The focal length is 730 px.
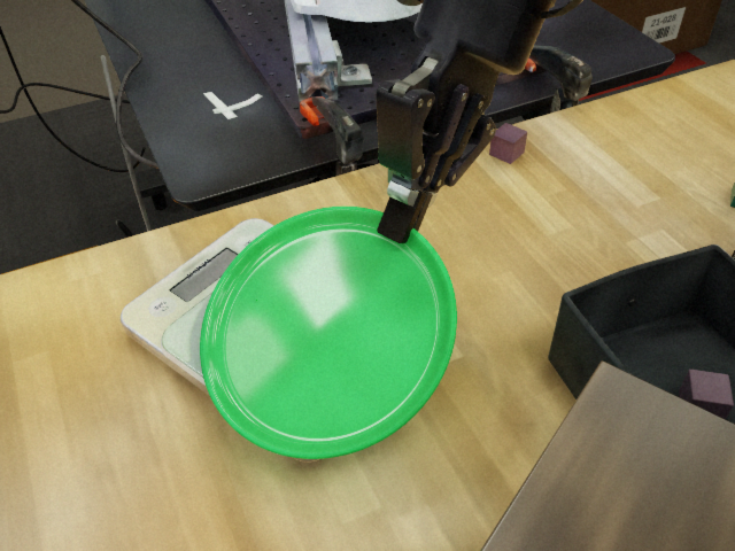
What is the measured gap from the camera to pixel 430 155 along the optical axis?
1.515 feet

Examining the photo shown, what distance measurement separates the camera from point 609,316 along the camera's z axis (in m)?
0.528

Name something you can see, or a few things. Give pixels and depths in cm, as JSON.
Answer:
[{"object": "green plate", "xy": [318, 340], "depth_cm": 47.4}, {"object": "purple cube", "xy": [511, 145], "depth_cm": 69.0}]

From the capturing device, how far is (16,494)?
467 mm

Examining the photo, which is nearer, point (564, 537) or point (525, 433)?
point (564, 537)

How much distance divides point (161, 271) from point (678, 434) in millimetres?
429

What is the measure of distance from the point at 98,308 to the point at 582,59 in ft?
1.983

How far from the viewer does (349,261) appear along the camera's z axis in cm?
49.6

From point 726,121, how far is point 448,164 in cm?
42.5

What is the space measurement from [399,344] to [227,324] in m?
0.124

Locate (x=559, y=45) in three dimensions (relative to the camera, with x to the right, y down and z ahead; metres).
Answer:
(0.230, -0.276, 0.871)

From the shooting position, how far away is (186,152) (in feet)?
2.389

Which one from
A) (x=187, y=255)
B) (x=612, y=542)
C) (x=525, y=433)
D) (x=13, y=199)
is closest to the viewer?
(x=612, y=542)

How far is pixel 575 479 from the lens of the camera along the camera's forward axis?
309 millimetres

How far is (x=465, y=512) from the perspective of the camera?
0.453 m

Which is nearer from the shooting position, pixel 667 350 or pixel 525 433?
pixel 525 433

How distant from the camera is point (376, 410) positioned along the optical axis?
44.9cm

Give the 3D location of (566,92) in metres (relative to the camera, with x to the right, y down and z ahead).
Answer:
(0.213, -0.196, 0.778)
